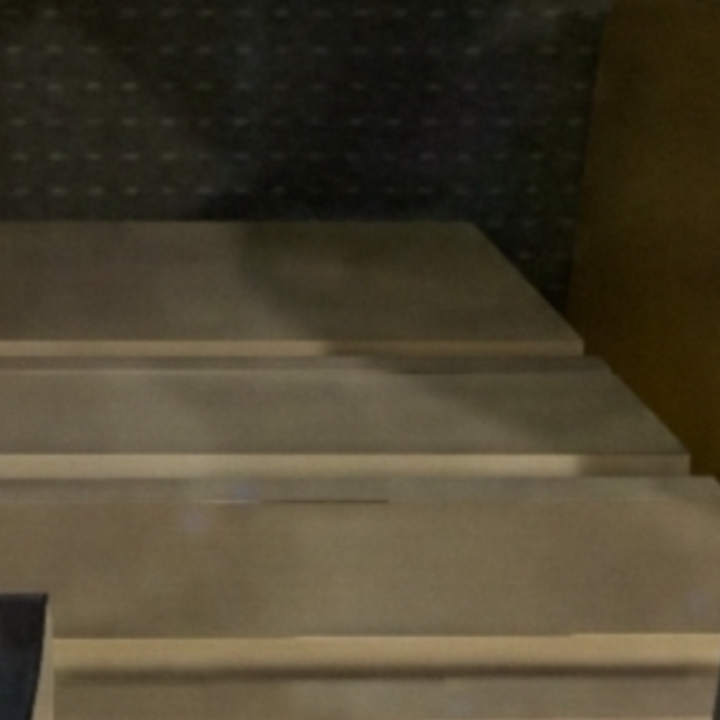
From the lens, the surface at <529, 519> is about 46.6 cm away.
From the viewpoint of this photo, the wooden furniture located at <208, 299> is 70.9 cm away.
The distance between the lens and the surface at <266, 21> is 93.0 cm.
Out of the surface at <8, 549> and the surface at <226, 266>, the one further from the camera is the surface at <226, 266>.
Of the surface at <615, 488> and the surface at <564, 685>, the one farther from the camera is the surface at <615, 488>.
The camera depth at the surface at <127, 39> is 91.9 cm.
